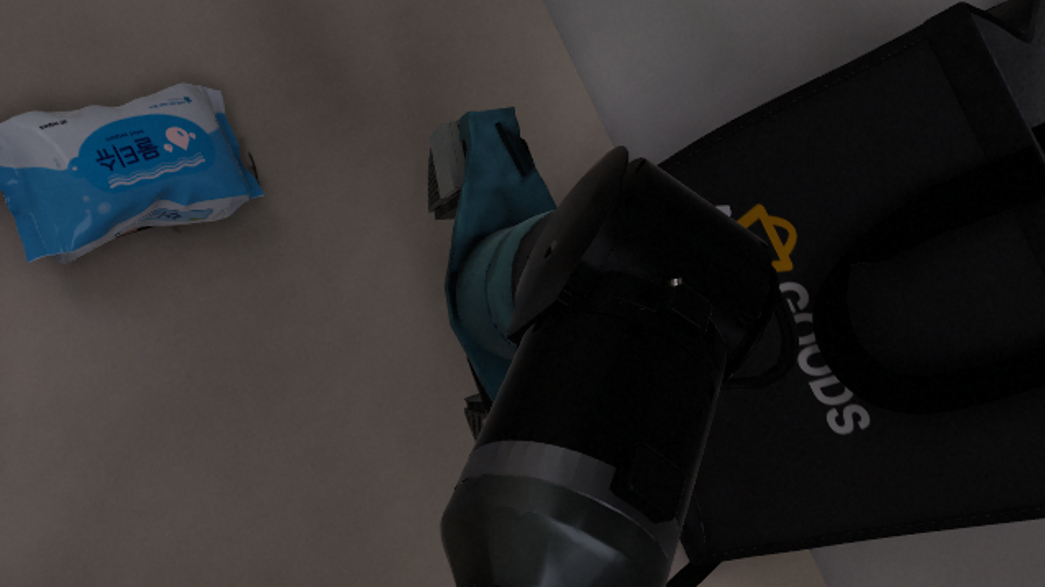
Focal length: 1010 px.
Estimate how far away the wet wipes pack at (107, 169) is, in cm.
56.9
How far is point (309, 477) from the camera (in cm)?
62.9
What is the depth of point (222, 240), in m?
0.646
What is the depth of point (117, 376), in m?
0.580
